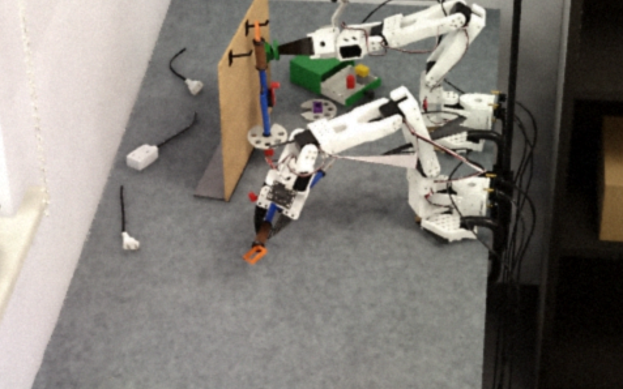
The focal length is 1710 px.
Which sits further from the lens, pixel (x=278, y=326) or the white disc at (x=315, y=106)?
white disc at (x=315, y=106)
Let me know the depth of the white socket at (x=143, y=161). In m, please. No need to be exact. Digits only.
2.8
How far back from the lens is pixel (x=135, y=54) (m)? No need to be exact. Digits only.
2.9
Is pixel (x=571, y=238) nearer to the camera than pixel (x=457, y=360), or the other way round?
pixel (x=457, y=360)
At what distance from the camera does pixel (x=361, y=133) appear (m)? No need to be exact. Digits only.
2.5
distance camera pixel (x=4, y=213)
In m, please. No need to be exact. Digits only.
2.2
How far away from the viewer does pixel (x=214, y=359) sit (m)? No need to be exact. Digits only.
2.4
